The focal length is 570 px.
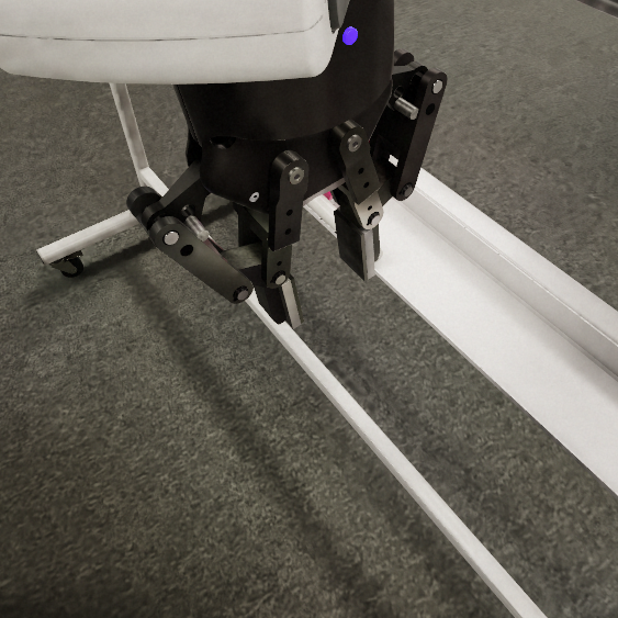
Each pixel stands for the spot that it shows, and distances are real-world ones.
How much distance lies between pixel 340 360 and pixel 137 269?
53.5 cm

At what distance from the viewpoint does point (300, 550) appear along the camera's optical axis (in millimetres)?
944

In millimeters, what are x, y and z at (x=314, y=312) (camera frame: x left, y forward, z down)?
(-14, 1261, 7)

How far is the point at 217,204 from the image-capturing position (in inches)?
58.71

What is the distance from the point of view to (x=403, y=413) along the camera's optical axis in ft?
3.611

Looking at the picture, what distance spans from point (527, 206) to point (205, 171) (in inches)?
56.77

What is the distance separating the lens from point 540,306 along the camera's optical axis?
40.1 centimetres

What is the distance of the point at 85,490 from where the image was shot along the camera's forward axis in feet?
3.326

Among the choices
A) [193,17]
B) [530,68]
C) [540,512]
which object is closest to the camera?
[193,17]

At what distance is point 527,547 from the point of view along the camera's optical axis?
0.941 m

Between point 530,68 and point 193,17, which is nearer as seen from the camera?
point 193,17

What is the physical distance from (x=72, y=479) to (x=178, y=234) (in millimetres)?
965

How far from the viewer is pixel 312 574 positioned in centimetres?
92.0

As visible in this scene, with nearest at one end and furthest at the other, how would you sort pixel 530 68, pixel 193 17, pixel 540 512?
1. pixel 193 17
2. pixel 540 512
3. pixel 530 68

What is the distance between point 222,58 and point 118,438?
1.076 metres

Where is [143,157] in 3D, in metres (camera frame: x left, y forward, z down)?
(0.354, 1.231, -0.326)

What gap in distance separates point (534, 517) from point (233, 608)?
0.521 meters

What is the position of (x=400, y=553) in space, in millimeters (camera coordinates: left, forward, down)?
(-151, 938, 402)

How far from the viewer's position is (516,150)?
1636 mm

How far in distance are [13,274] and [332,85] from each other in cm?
136.4

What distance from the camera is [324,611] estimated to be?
2.906 ft
